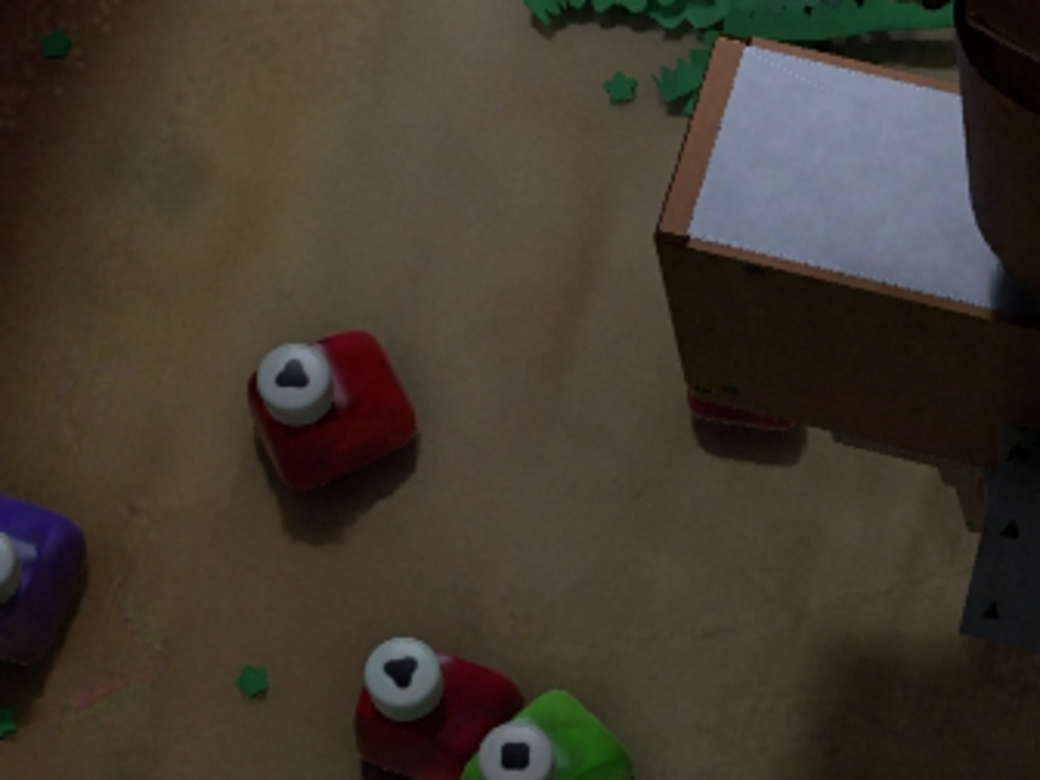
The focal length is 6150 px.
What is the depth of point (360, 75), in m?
1.34
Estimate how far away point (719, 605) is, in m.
1.28
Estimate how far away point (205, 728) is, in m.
1.28
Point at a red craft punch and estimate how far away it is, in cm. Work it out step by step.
Pixel: (332, 388)
Edge pixels: (260, 437), (395, 369)
Span in pixels = sqrt((395 - 260)**2 + (437 - 369)**2) = 151 px
True span ~ 3.2 cm
Distance = focal length * true span / span in pixels = 6150 * 3.2 / 151 = 130.3 cm
